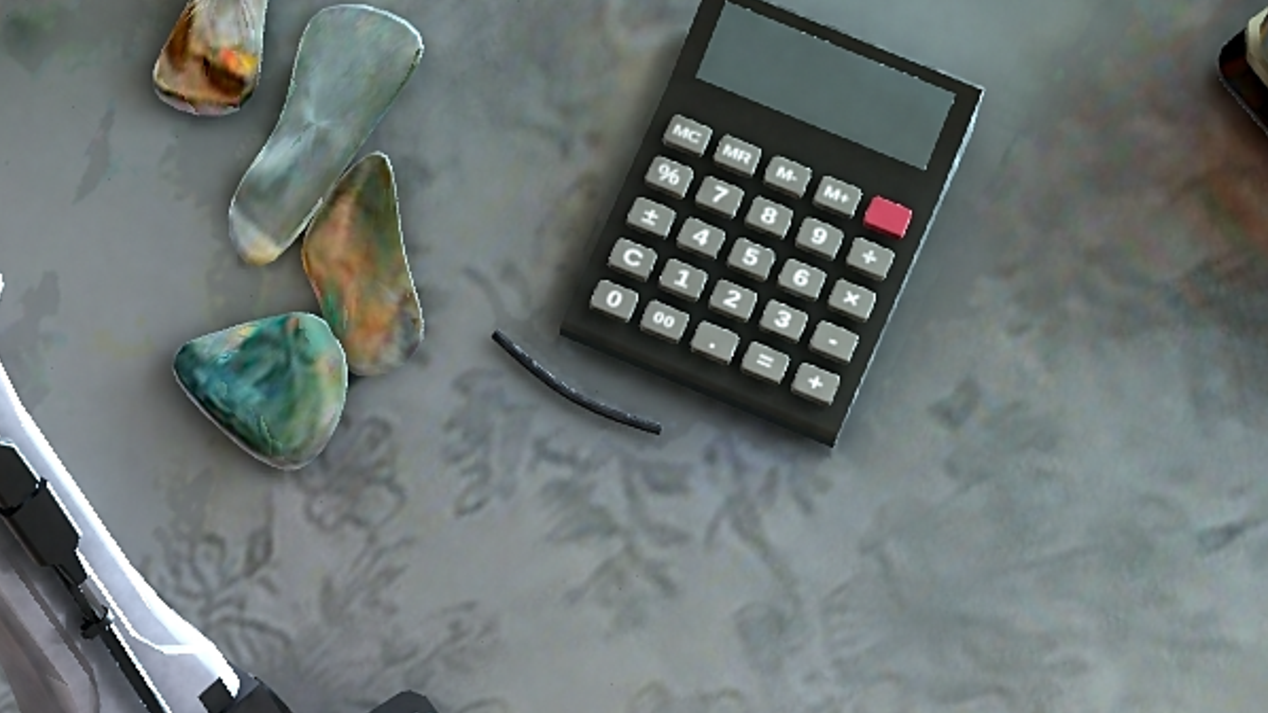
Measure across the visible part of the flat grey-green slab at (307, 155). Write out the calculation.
Physical span ≈ 11.4 cm
Edges: (252, 265), (380, 10)
Apparent span = √((380 − 252)² + (265 − 10)²) = 285 px
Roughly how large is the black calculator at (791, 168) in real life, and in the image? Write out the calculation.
Physical span ≈ 14.8 cm
Edges: (695, 392), (850, 34)
Apparent span = √((850 − 695)² + (392 − 34)²) = 390 px
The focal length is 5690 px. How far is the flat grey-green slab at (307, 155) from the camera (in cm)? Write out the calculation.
Distance from the camera = focal length × physical span ÷ apparent span = 5690 × 11.4 ÷ 285 = 227.6 cm
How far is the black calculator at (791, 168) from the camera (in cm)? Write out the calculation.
Distance from the camera = focal length × physical span ÷ apparent span = 5690 × 14.8 ÷ 390 = 215.9 cm
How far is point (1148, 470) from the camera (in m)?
2.136
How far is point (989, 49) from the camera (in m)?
2.197
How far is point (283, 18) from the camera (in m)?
2.192
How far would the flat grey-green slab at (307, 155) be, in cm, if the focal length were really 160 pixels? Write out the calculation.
Distance from the camera = focal length × physical span ÷ apparent span = 160 × 11.4 ÷ 285 = 6.4 cm
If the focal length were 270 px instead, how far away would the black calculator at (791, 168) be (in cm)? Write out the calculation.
Distance from the camera = focal length × physical span ÷ apparent span = 270 × 14.8 ÷ 390 = 10.2 cm
